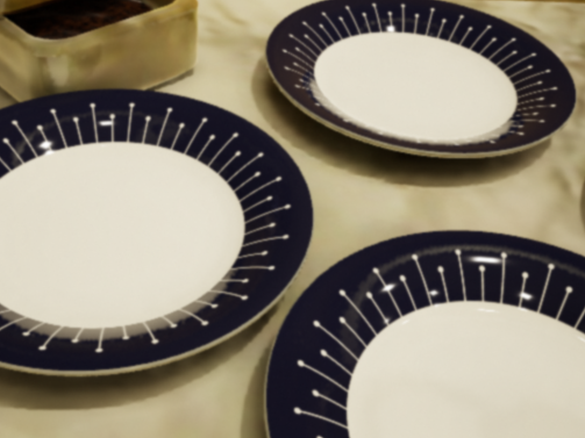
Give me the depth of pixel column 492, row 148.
31.5cm
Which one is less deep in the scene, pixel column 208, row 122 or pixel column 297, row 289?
pixel column 297, row 289
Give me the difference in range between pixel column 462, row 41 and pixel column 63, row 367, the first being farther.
19.3cm
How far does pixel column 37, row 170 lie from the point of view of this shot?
29.6cm
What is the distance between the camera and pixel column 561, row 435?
22.8cm
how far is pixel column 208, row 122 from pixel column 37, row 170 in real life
7.3cm
